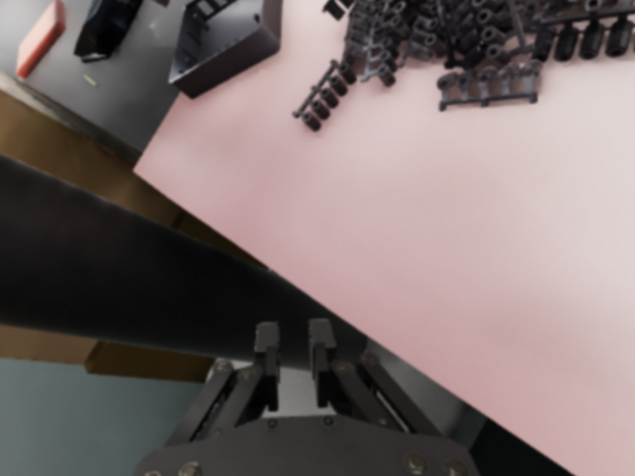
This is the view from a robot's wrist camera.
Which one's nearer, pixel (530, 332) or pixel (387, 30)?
Pixel (530, 332) is nearer.
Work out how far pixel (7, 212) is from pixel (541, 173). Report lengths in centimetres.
That's roughly 32.3 centimetres.
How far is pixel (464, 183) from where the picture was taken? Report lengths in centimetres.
Somewhere near 20.8 centimetres.
